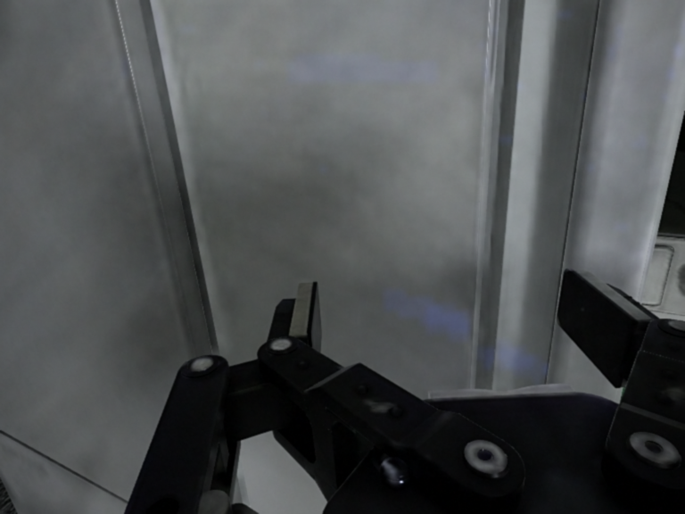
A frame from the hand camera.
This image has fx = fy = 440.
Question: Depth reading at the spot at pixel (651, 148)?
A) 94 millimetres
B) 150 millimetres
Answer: B

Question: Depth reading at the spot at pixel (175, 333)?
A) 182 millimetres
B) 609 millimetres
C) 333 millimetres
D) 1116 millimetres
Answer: C

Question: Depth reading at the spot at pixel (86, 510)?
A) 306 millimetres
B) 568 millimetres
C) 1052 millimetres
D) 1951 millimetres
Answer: B

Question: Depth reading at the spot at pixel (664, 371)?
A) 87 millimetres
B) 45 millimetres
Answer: A

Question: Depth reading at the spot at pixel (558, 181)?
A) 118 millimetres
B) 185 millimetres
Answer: B

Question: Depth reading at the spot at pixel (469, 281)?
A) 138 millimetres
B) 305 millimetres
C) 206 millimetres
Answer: C

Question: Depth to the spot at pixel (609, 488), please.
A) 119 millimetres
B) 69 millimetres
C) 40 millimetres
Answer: B

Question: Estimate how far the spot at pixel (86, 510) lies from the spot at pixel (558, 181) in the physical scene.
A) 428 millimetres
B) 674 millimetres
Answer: B

